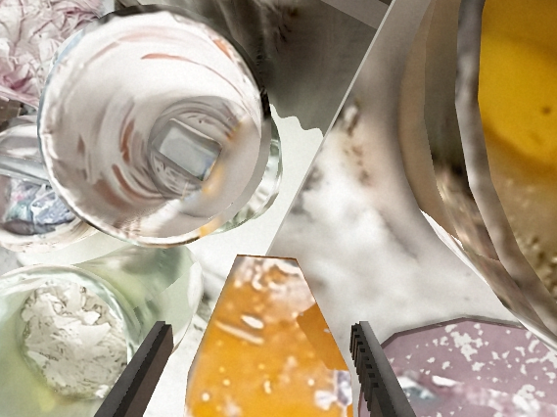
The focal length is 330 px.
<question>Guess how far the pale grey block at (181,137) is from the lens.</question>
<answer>581 millimetres, roughly.</answer>
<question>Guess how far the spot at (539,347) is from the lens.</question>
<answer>151 millimetres, roughly.</answer>
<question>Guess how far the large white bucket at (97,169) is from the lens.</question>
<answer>452 millimetres, roughly.</answer>
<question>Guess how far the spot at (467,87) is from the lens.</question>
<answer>72 millimetres, roughly.</answer>
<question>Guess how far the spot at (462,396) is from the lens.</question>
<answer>152 millimetres, roughly.</answer>
